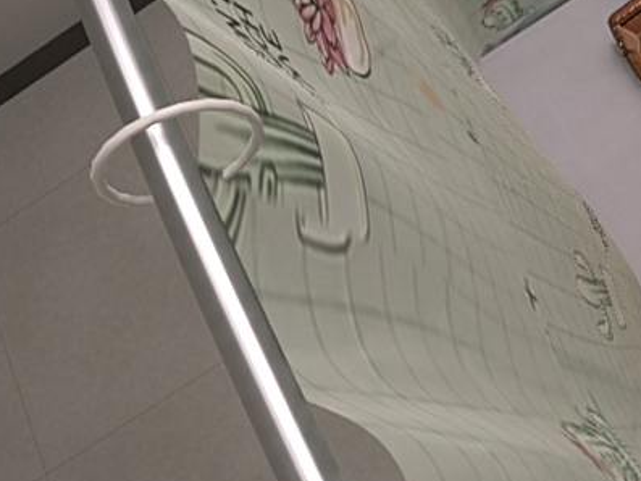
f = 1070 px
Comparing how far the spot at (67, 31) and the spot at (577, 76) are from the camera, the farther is the spot at (67, 31).
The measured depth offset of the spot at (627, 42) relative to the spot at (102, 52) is ninety-two centimetres.
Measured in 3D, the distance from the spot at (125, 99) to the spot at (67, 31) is two hundred forty-three centimetres.
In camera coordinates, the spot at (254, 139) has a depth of thirty-seven centimetres.
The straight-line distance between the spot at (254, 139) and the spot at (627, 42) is one hundred two centimetres.
